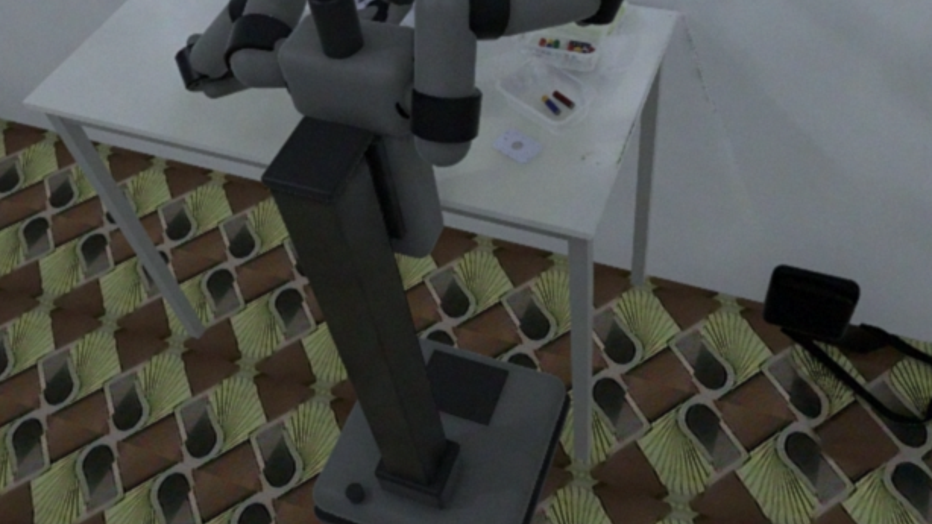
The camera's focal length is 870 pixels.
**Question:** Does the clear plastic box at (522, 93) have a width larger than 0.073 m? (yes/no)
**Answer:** Yes

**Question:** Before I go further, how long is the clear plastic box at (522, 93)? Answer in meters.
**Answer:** 0.17

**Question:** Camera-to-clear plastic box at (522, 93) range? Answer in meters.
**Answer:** 1.66

